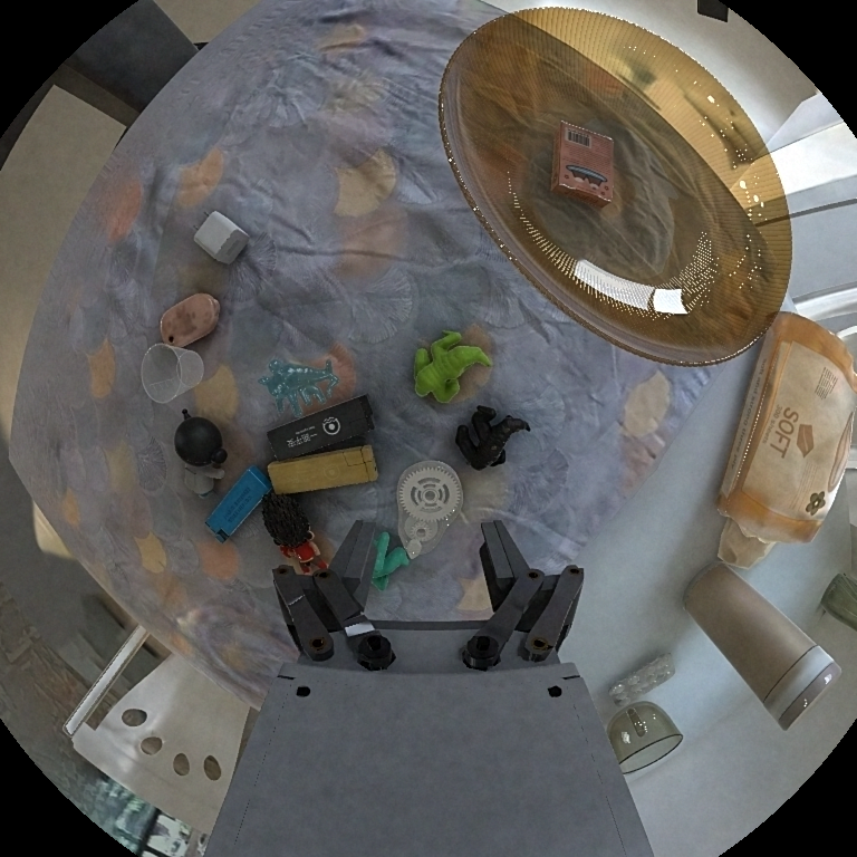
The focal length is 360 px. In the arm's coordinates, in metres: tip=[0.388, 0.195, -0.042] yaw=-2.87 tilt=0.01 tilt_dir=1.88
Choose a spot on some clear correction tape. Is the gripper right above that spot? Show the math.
Clear correction tape: at (421, 508)
Going straight down, the gripper lands at: (428, 507)
Gap right in the image ~ -0.005 m
Gap up in the image ~ -0.001 m
Image right, in the arm's axes = (cos(yaw), sin(yaw)) = (cos(-2.87), sin(-2.87)) = (-0.963, -0.268)
Image up, in the arm's axes = (-sin(yaw), cos(yaw)) = (0.268, -0.963)
Move = gap right * image right + gap up * image up = -0.005 * (-0.963, -0.268) + (-0.001) * (0.268, -0.963) = (0.005, 0.002) m
New position = tip + move = (0.388, 0.195) + (0.005, 0.002) = (0.393, 0.197) m
Length of the move = sqrt(0.005**2 + 0.002**2) = 0.005 m
Lined up (within 0.02 m)? 0.005 < 0.02, so yes
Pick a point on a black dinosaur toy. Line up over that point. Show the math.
Black dinosaur toy: at (481, 423)
Going straight down, the gripper lands at: (428, 507)
Gap right in the image ~ 0.034 m
Gap up in the image ~ 0.061 m
Image right, in the arm's axes = (cos(yaw), sin(yaw)) = (cos(-2.87), sin(-2.87)) = (-0.963, -0.268)
Image up, in the arm's axes = (-sin(yaw), cos(yaw)) = (0.268, -0.963)
Move = gap right * image right + gap up * image up = 0.034 * (-0.963, -0.268) + 0.061 * (0.268, -0.963) = (-0.016, -0.068) m
New position = tip + move = (0.388, 0.195) + (-0.016, -0.068) = (0.372, 0.127) m
Length of the move = sqrt((-0.016)**2 + (-0.068)**2) = 0.070 m
Lined up before the move (within 0.02 m)? 0.070 >= 0.02, so no
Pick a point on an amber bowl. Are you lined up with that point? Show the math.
Amber bowl: at (674, 174)
Going straight down, the gripper lands at: (428, 507)
Gap right in the image ~ 0.204 m
Gap up in the image ~ 0.272 m
Image right, in the arm's axes = (cos(yaw), sin(yaw)) = (cos(-2.87), sin(-2.87)) = (-0.963, -0.268)
Image up, in the arm's axes = (-sin(yaw), cos(yaw)) = (0.268, -0.963)
Move = gap right * image right + gap up * image up = 0.204 * (-0.963, -0.268) + 0.272 * (0.268, -0.963) = (-0.124, -0.317) m
New position = tip + move = (0.388, 0.195) + (-0.124, -0.317) = (0.264, -0.122) m
Length of the move = sqrt((-0.124)**2 + (-0.317)**2) = 0.340 m
Lined up (within 0.02 m)? 0.340 >= 0.02, so no
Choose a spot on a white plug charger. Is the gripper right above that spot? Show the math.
White plug charger: at (224, 237)
Going straight down, the gripper lands at: (428, 507)
Gap right in the image ~ -0.139 m
Gap up in the image ~ 0.192 m
Image right, in the arm's axes = (cos(yaw), sin(yaw)) = (cos(-2.87), sin(-2.87)) = (-0.963, -0.268)
Image up, in the arm's axes = (-sin(yaw), cos(yaw)) = (0.268, -0.963)
Move = gap right * image right + gap up * image up = -0.139 * (-0.963, -0.268) + 0.192 * (0.268, -0.963) = (0.185, -0.148) m
New position = tip + move = (0.388, 0.195) + (0.185, -0.148) = (0.573, 0.047) m
Length of the move = sqrt(0.185**2 + (-0.148)**2) = 0.237 m
Lined up (within 0.02 m)? 0.237 >= 0.02, so no
